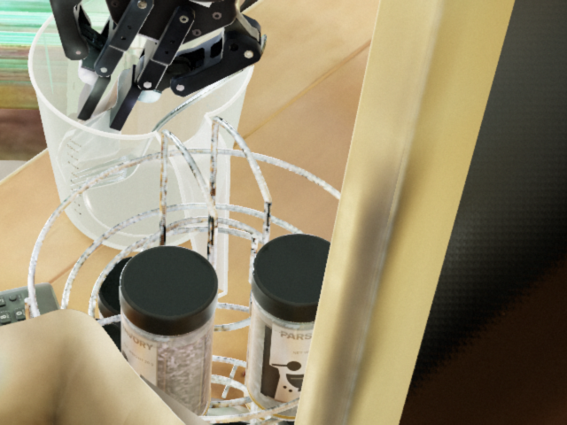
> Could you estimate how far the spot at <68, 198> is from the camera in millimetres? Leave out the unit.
1010
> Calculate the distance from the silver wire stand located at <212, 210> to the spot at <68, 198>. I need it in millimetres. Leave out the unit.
134
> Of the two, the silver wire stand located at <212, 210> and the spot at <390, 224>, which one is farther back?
silver wire stand located at <212, 210>
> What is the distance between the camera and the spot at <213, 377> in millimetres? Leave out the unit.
1098
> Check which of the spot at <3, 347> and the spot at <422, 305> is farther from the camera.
spot at <3, 347>
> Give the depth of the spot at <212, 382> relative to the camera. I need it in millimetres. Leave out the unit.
1152
